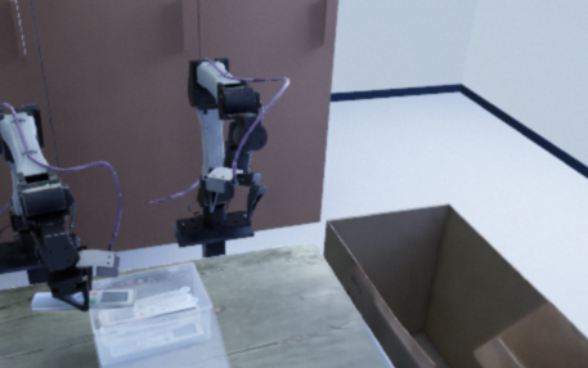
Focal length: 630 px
Out of the large white remote at 129,297 and the spot at 5,270, the one further from the camera is the spot at 5,270.
Out of the spot at 359,290 and the spot at 125,164, the one further from the camera is the spot at 125,164.
Out of the spot at 335,223 and the spot at 104,124, the one further from the camera is the spot at 104,124.
Out of the spot at 5,201 and the spot at 281,227, the one further from the camera is the spot at 281,227.
The spot at 359,290 and the large white remote at 129,297 are 0.8 m apart.
